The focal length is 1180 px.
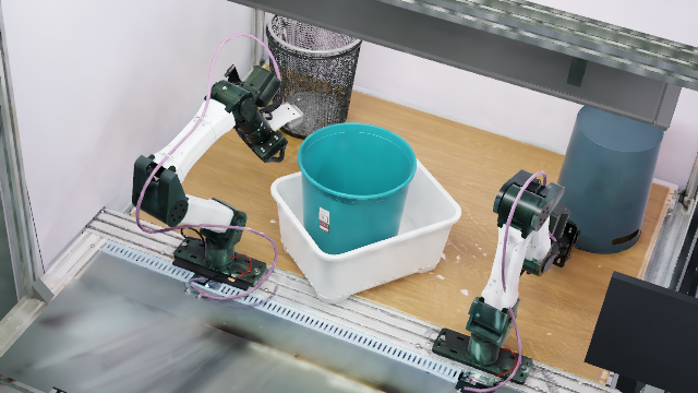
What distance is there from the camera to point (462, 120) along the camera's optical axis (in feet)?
10.05

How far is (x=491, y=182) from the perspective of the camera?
113.12 inches

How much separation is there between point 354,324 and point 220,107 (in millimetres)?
549

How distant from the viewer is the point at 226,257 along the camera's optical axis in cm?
254.3

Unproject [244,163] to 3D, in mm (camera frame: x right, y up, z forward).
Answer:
(-253, 81, 2864)

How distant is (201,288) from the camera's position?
2.54 meters

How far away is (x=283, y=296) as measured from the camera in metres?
2.53

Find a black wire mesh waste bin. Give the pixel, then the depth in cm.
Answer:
[356, 47], 280.8 cm

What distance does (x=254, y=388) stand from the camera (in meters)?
2.33

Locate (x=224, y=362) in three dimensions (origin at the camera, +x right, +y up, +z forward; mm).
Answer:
(-252, -335, 2378)

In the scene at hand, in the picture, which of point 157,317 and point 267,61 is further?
point 267,61

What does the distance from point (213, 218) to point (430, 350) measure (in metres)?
0.53

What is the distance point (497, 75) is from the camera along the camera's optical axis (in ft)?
5.59

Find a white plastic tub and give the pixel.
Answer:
(423, 246)

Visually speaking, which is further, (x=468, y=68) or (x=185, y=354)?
(x=185, y=354)

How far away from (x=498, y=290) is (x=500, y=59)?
28.36 inches

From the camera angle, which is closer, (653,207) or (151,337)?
(151,337)

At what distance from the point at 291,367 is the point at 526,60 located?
0.95m

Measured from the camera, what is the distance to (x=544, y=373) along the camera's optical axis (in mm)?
2413
